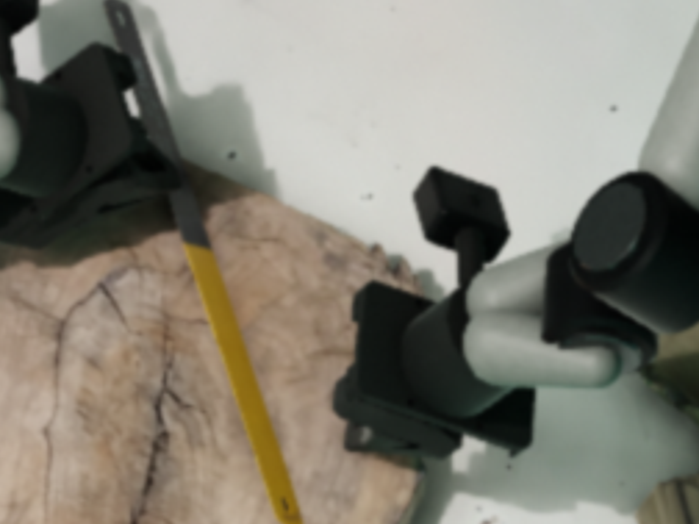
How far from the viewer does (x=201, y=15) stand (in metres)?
2.92

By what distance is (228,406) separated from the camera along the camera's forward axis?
277.4cm

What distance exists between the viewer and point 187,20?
9.586ft

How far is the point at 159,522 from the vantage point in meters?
2.74

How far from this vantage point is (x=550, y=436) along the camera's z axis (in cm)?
280.8

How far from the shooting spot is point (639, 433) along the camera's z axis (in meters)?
2.81

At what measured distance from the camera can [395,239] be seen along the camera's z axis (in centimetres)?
286.1

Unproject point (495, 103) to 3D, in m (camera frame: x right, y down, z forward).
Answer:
(0.079, -0.086, 2.905)

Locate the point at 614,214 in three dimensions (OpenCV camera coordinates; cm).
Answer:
(12.6, -2.2, 255.6)

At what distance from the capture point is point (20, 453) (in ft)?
9.04

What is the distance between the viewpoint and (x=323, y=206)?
9.413ft
